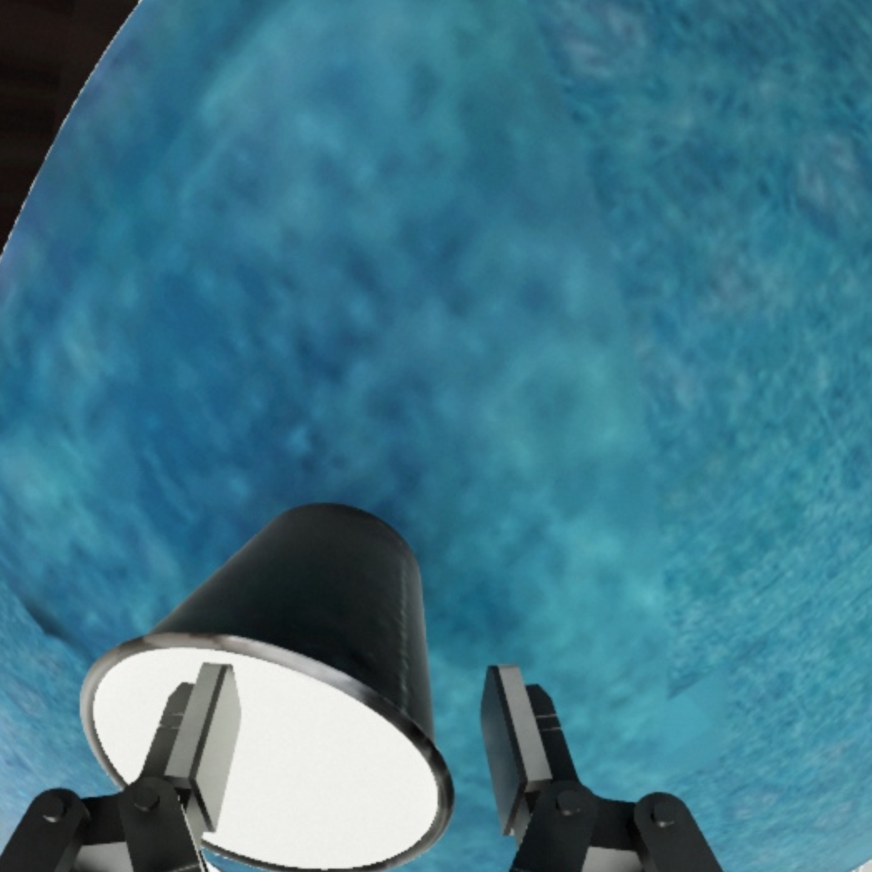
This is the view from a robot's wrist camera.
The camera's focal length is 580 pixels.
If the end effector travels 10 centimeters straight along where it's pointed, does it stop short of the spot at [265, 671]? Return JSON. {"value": false}
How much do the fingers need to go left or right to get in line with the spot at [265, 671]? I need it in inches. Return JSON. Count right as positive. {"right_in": -1.3}
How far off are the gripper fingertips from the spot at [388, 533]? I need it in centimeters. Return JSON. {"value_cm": 5.9}
